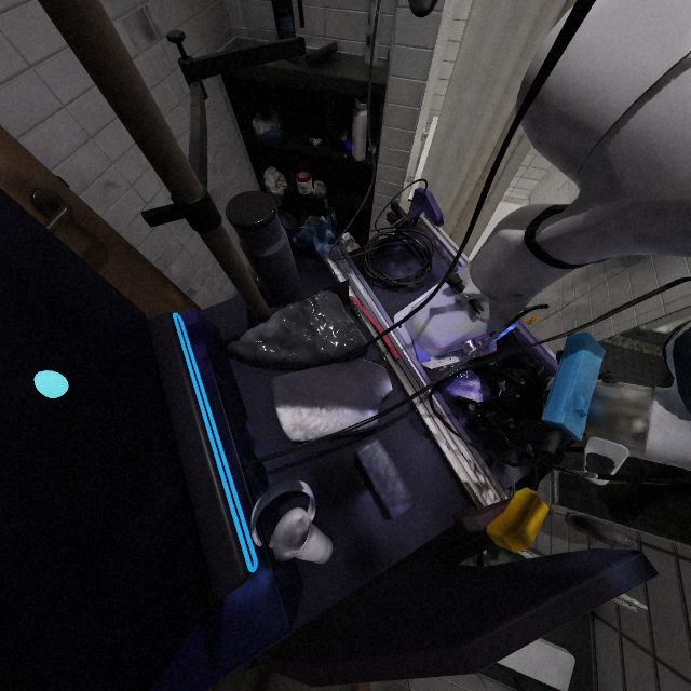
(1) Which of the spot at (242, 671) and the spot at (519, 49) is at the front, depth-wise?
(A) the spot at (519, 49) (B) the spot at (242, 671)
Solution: (B)
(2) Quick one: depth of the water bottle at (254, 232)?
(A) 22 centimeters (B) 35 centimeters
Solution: (B)
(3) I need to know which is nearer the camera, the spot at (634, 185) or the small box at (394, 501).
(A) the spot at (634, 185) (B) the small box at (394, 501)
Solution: (A)
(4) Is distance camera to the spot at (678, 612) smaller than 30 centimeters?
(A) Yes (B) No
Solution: (B)
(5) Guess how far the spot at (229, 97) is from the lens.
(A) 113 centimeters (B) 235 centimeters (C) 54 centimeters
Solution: (A)
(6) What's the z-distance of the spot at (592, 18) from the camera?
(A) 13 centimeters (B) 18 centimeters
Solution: (B)
